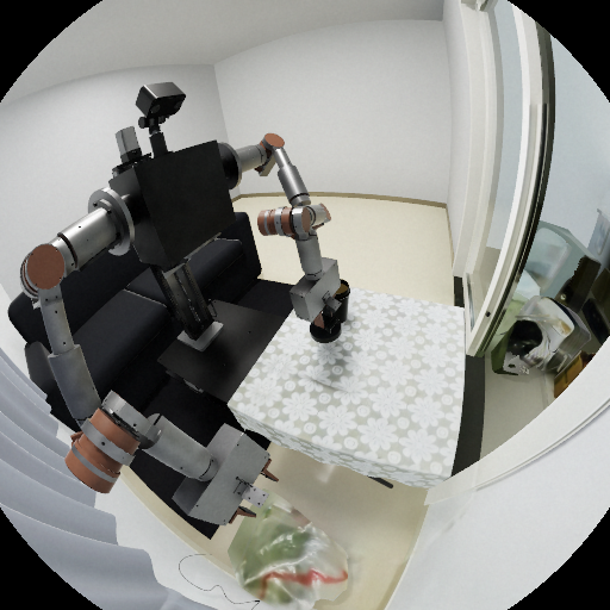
Seen from the camera, which is farther off, the sliding glass door seen at (x=517, y=130) or the clear plastic bag seen at (x=302, y=561)? Tell me briefly. Probably the sliding glass door.
What depth does the camera see the black lid seen at (x=332, y=323) at? Report lengths in inches. Tell me briefly. Somewhere near 26.2 inches.
How far is the surface at (x=53, y=387) from where the picture was taken? Report lengths in inches. Tell me briefly. 26.6 inches or so.
